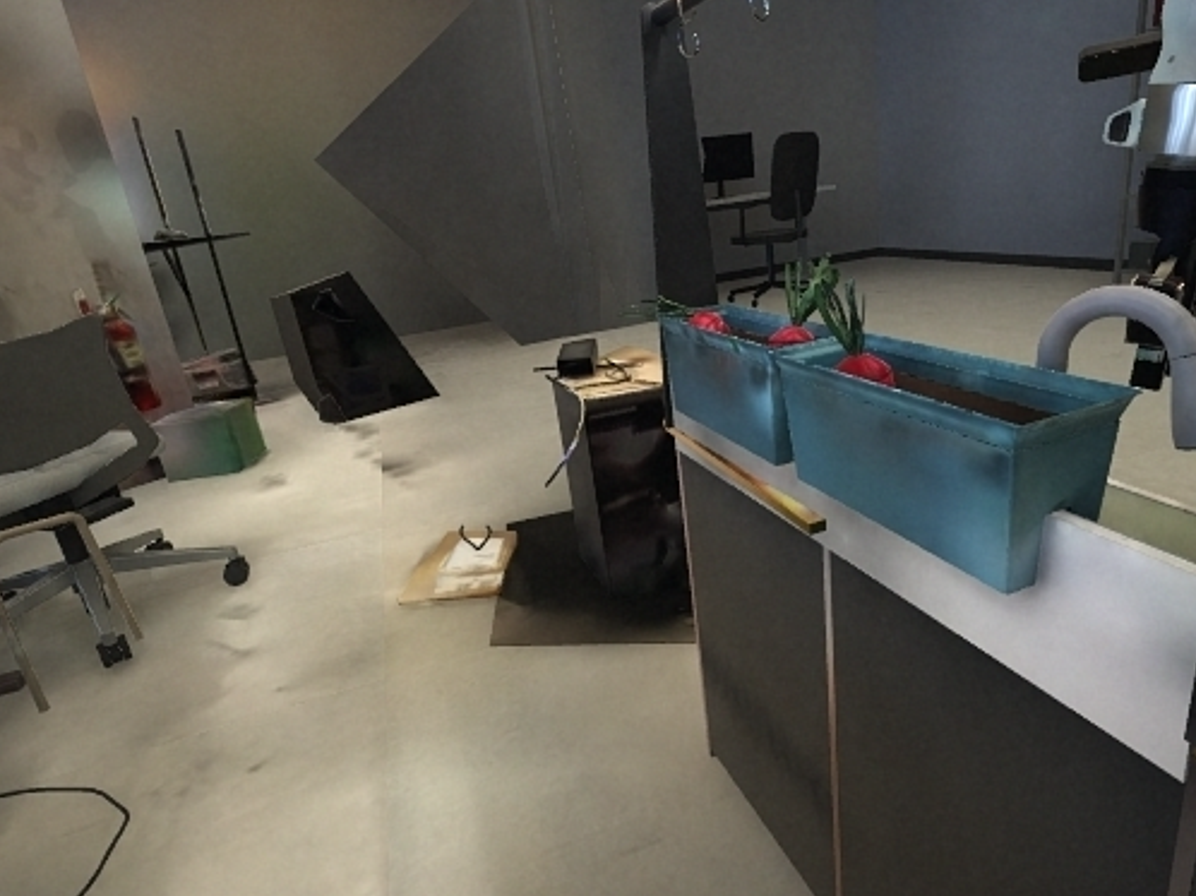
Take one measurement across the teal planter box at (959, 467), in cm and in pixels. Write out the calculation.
Physical size ≈ 24.3 cm
Opposite edges: (790, 433), (1101, 497)
Size in pixels = √((1101 - 790)² + (497 - 433)²) = 318 px
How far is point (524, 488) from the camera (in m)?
2.37
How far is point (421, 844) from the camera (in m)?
1.08
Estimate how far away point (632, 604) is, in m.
1.62
